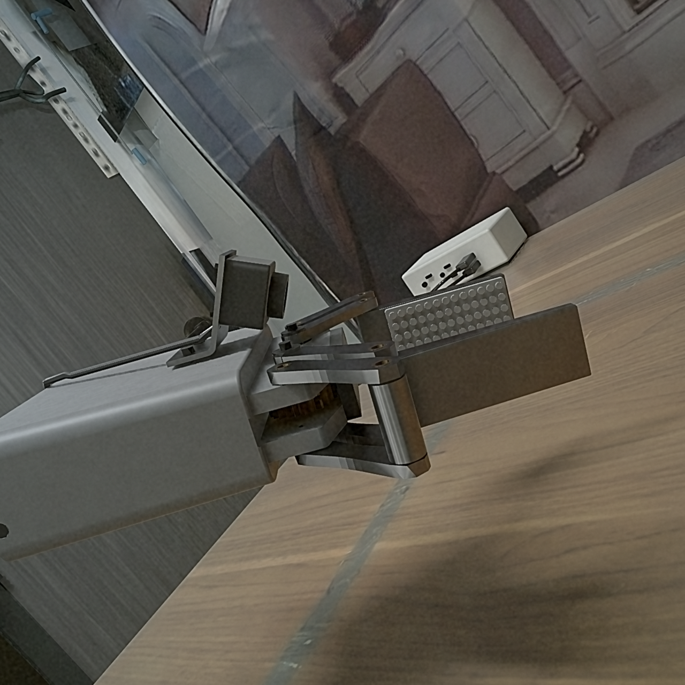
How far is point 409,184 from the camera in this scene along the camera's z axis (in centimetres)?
83.6

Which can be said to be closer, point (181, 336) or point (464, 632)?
point (464, 632)

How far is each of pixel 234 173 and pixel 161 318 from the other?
1.02 meters

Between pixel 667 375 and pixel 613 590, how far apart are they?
140 mm

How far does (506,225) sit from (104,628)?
1.37 m

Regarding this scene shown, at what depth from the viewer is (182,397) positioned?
202mm

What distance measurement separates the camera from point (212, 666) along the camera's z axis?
1.220 ft

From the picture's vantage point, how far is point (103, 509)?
0.21 meters

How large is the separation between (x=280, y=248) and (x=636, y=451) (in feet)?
5.74

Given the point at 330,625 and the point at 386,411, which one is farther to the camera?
the point at 330,625

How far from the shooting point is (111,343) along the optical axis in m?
1.78

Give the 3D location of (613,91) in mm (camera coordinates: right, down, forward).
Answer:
(280, -259, 662)

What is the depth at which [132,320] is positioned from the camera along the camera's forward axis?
6.041 feet

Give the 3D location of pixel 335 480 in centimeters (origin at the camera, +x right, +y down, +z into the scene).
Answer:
(-0.6, 10.8, 49.9)

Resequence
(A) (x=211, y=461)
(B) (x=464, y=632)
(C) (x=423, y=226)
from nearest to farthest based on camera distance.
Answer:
(A) (x=211, y=461)
(B) (x=464, y=632)
(C) (x=423, y=226)

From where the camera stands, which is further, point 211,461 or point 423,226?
point 423,226

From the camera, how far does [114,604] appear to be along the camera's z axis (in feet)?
5.14

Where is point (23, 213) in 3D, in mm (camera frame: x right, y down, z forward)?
(-863, -349, 1737)

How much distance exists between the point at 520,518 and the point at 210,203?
188.5 centimetres

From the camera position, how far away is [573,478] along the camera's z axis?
0.30m

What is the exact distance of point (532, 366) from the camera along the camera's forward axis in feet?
0.65

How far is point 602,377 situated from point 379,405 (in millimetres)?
240

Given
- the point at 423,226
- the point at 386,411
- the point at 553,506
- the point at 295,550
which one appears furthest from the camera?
the point at 423,226
